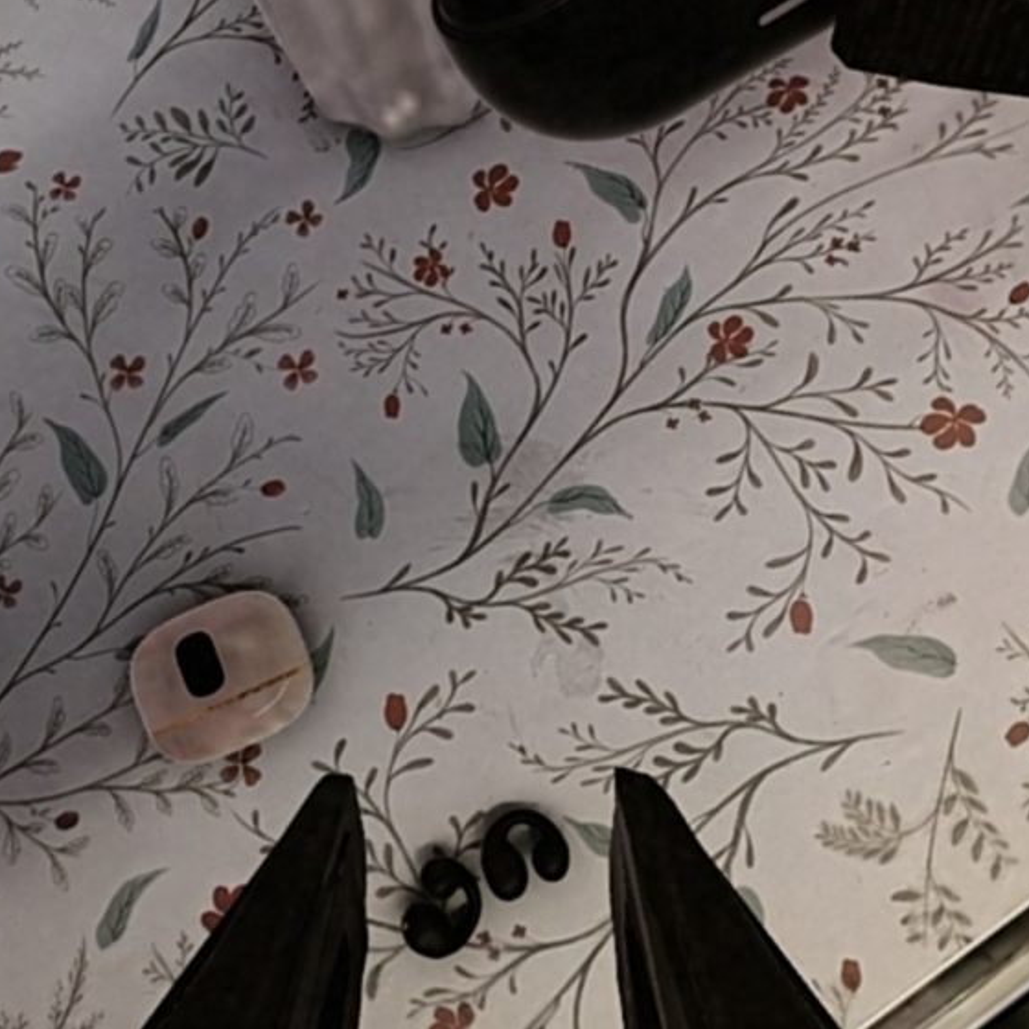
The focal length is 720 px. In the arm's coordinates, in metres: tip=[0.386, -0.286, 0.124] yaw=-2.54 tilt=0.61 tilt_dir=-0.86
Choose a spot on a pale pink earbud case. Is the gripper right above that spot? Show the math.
Pale pink earbud case: at (196, 678)
Going straight down, the gripper lands at: (522, 641)
Offset right in the image: about -0.097 m
Offset up in the image: about -0.009 m
Image right, in the arm's axes = (cos(yaw), sin(yaw)) = (cos(-2.54), sin(-2.54)) = (-0.824, -0.566)
Image up, in the arm's axes = (-sin(yaw), cos(yaw)) = (0.566, -0.824)
Move = offset right * image right + offset up * image up = -0.097 * (-0.824, -0.566) + (-0.009) * (0.566, -0.824) = (0.075, 0.062) m
Goal = tip + move = (0.386, -0.286) + (0.075, 0.062) = (0.461, -0.224) m
Length of the move = sqrt(0.075^2 + 0.062^2) = 0.097 m
Lined up (within 0.02 m)? 0.097 >= 0.02, so no
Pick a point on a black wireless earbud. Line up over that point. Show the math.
Black wireless earbud: at (505, 860)
Going straight down, the gripper lands at: (522, 641)
Offset right in the image: about -0.004 m
Offset up in the image: about -0.061 m
Image right, in the arm's axes = (cos(yaw), sin(yaw)) = (cos(-2.54), sin(-2.54)) = (-0.824, -0.566)
Image up, in the arm's axes = (-sin(yaw), cos(yaw)) = (0.566, -0.824)
Move = offset right * image right + offset up * image up = -0.004 * (-0.824, -0.566) + (-0.061) * (0.566, -0.824) = (-0.031, 0.053) m
Goal = tip + move = (0.386, -0.286) + (-0.031, 0.053) = (0.355, -0.233) m
Length of the move = sqrt((-0.031)^2 + 0.053^2) = 0.061 m
Lined up before the move (within 0.02 m)? 0.061 >= 0.02, so no
